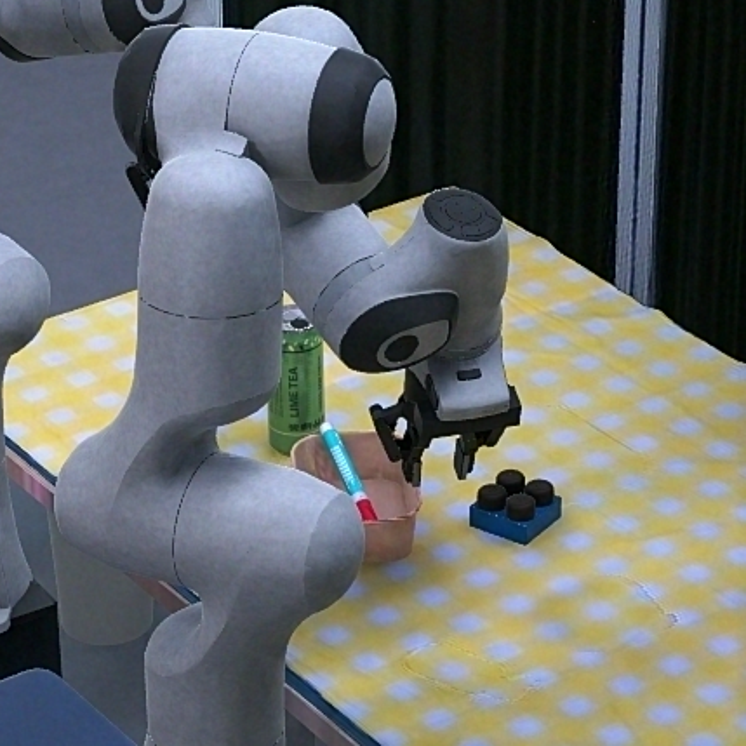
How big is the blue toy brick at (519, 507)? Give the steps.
Actual size ≈ 8.3 cm
Opposite edges: (476, 492), (556, 520)
Size in the image = √((556 − 476)² + (520 − 492)²) = 85 px
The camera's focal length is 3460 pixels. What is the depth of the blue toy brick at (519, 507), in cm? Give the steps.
Depth = focal length × actual size ÷ size in the image = 3460 × 8.3 ÷ 85 = 337.9 cm
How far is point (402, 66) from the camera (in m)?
4.059
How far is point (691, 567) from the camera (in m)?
3.219
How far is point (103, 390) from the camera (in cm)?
355.4
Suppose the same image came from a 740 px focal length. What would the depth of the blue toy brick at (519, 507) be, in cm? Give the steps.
Depth = focal length × actual size ÷ size in the image = 740 × 8.3 ÷ 85 = 72.3 cm
